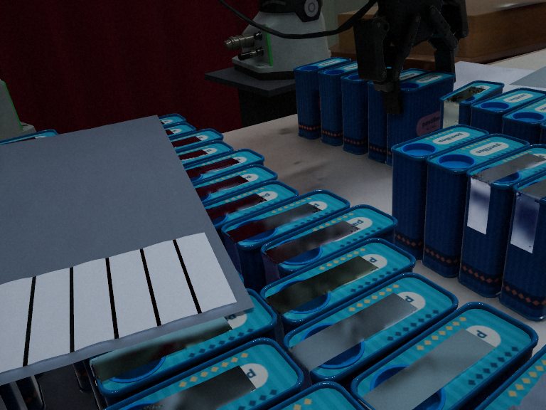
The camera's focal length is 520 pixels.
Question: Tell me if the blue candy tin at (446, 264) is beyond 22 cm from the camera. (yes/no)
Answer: Yes.

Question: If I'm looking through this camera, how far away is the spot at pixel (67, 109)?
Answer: 211 cm.

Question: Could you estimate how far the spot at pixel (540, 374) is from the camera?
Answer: 20 cm.

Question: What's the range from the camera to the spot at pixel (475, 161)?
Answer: 37 cm.

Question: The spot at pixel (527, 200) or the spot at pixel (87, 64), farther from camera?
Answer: The spot at pixel (87, 64).

